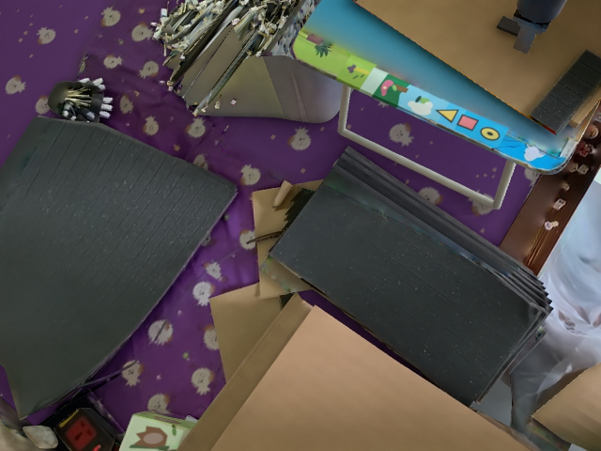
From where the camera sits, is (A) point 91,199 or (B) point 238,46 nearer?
(B) point 238,46

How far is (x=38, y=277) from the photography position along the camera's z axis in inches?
39.49

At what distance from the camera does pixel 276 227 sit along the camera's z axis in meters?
1.017

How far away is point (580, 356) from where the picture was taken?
0.877 meters

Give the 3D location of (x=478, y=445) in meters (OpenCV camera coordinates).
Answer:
(0.255, 0.316, 0.803)

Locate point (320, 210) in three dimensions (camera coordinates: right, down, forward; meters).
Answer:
(0.035, -0.025, 0.964)

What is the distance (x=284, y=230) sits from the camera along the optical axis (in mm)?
1013

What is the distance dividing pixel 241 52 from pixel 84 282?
492mm

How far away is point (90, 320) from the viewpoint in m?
0.974

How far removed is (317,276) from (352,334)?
11.8cm

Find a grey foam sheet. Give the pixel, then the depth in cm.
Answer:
[86,264], 102.0 cm

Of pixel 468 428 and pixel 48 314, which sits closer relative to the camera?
pixel 468 428

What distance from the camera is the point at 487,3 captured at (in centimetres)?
75.0

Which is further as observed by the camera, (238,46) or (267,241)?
(267,241)

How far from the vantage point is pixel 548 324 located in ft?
3.056

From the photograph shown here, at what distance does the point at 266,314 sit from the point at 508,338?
1.299 ft

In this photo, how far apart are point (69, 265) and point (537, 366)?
0.816 metres

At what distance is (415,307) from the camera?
2.914ft
